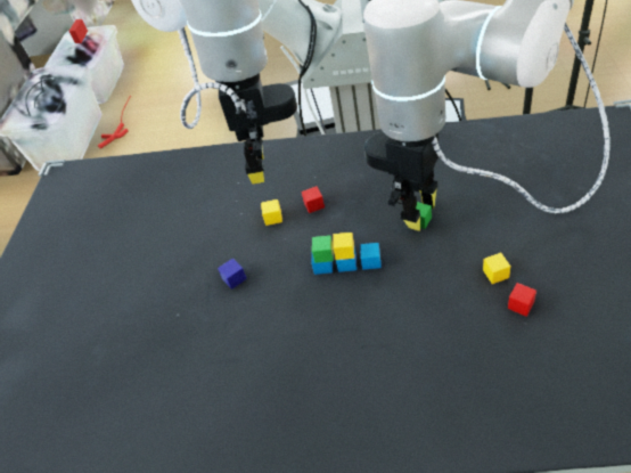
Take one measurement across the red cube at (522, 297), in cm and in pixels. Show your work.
Actual span ≈ 4.1 cm
Opposite edges: (516, 312), (527, 286)
Span in pixels = sqrt((527 - 516)^2 + (312 - 286)^2) = 28 px
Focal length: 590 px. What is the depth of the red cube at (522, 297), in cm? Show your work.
Distance = focal length * actual span / span in pixels = 590 * 4.1 / 28 = 86.4 cm
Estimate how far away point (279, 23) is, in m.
1.347
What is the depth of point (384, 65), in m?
0.758
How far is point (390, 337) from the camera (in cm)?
85.7
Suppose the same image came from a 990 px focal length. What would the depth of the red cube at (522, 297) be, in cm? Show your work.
Distance = focal length * actual span / span in pixels = 990 * 4.1 / 28 = 145.0 cm
